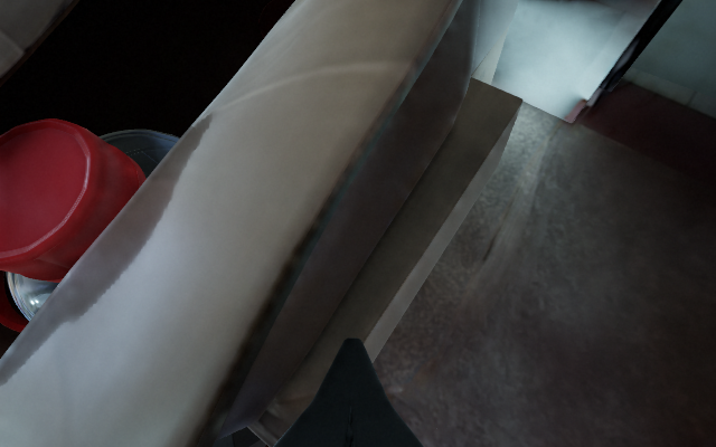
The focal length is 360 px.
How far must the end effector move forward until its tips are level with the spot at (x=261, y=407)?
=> 245mm
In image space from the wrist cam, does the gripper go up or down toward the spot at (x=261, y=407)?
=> down
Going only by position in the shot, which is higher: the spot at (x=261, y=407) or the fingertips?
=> the fingertips
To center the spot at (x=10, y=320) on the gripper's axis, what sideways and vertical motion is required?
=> 240mm left, then 87mm down
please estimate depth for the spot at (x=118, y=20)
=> 374mm
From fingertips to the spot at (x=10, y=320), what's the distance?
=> 281mm
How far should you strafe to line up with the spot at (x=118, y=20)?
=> 249mm left
